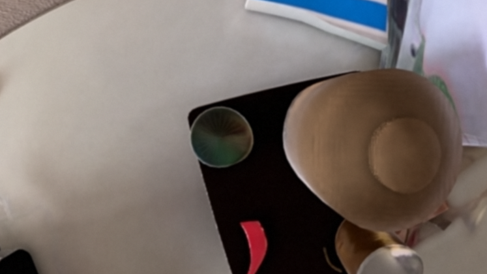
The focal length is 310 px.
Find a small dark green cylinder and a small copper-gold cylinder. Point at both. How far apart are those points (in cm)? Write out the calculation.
Small dark green cylinder: pixel (225, 133), depth ≈ 17.1 cm
Small copper-gold cylinder: pixel (375, 267), depth ≈ 16.3 cm
Difference across the image ≈ 11.4 cm
Depth difference = 17.1 - 16.3 = 0.8 cm
Straight-line distance = sqrt(difference across the image^2 + depth difference^2) = sqrt(11.4^2 + 0.8^2) = 11.4 cm
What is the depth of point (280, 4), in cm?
24.2
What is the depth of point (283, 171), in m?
0.21
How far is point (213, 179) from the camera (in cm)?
21.4
